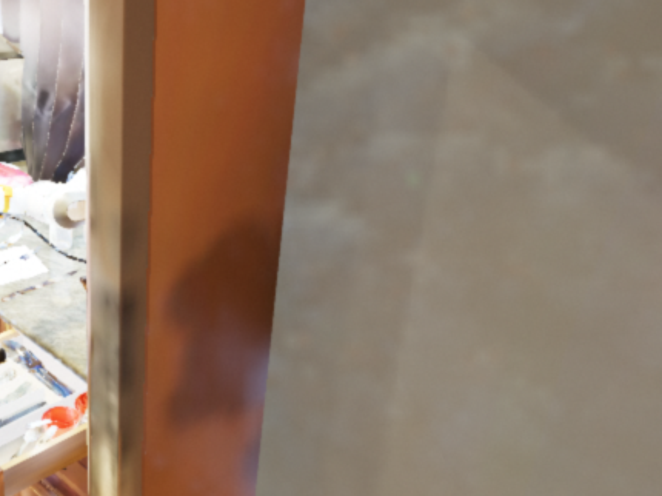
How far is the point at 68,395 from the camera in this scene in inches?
97.59

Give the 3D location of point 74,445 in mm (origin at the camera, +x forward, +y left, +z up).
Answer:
(2304, 604, -455)

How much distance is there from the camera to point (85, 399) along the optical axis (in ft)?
7.981

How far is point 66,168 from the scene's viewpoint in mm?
3058

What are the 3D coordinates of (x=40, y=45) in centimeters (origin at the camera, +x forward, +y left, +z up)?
(299.0, 88.1, 60.1)

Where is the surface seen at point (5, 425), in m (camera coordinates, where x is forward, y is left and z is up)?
(2.350, 0.776, -0.416)

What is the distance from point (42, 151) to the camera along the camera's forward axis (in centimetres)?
309.9

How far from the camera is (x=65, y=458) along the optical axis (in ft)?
7.537

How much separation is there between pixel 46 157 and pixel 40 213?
78.1 cm

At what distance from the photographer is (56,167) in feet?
10.093

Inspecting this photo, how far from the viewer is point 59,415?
2.393 meters

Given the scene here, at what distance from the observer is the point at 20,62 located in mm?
3070

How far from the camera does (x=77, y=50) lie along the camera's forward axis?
9.605 ft

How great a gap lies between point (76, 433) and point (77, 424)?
0.249 feet
